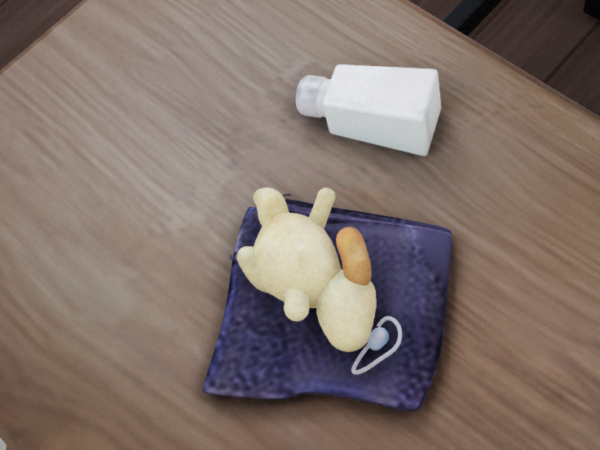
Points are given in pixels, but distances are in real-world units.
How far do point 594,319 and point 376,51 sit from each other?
0.198 meters

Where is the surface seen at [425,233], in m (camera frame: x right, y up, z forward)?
(0.063, -0.004, 0.539)

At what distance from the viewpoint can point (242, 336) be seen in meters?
0.522

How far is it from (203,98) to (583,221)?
21.9cm

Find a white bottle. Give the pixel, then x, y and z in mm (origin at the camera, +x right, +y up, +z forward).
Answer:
(377,118), at (40, 55, 557)

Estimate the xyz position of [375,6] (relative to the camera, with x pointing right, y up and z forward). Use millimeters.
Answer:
(44, 127, 630)

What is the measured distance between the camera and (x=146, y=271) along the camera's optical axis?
0.557 m

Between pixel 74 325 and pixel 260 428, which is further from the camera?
pixel 74 325

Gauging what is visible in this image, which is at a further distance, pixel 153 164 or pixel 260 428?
pixel 153 164

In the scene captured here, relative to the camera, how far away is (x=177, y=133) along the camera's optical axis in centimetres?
60.0

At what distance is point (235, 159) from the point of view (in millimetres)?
586

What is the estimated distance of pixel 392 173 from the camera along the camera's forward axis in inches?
22.46

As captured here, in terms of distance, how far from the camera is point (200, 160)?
1.932ft

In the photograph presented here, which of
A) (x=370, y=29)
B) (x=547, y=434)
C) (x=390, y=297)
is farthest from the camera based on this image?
(x=370, y=29)

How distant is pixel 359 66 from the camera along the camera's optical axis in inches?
22.50

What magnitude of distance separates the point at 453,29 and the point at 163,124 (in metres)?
0.173

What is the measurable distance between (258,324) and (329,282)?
46mm

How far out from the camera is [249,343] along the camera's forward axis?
519 millimetres
